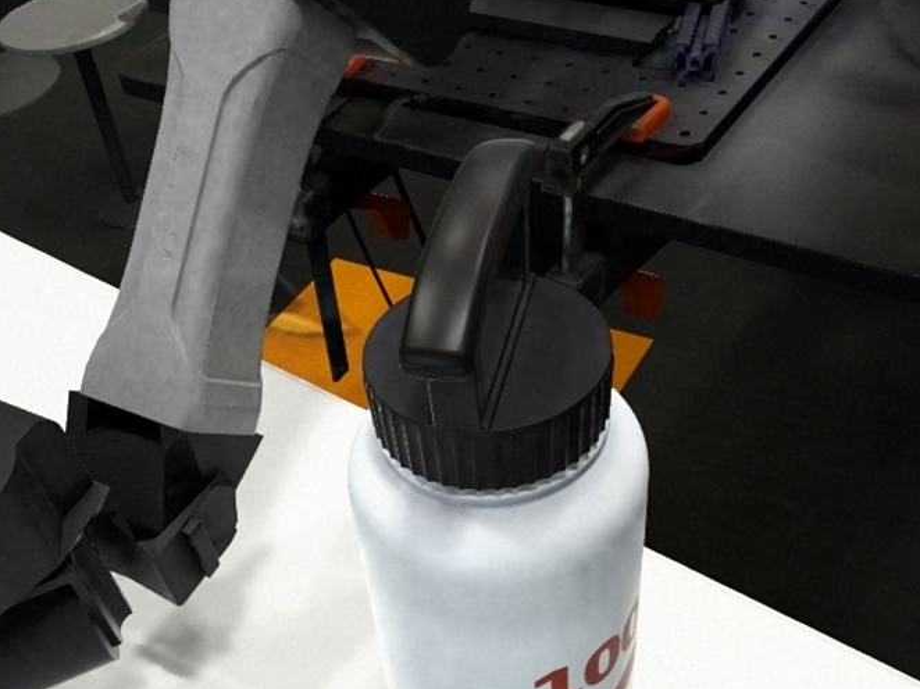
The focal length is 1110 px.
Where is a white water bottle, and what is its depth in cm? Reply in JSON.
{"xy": [480, 660], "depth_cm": 33.3}
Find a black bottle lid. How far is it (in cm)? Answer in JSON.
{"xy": [457, 389], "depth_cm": 27.1}
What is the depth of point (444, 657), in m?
0.338
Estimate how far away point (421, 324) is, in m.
0.252
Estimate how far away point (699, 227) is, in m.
0.591
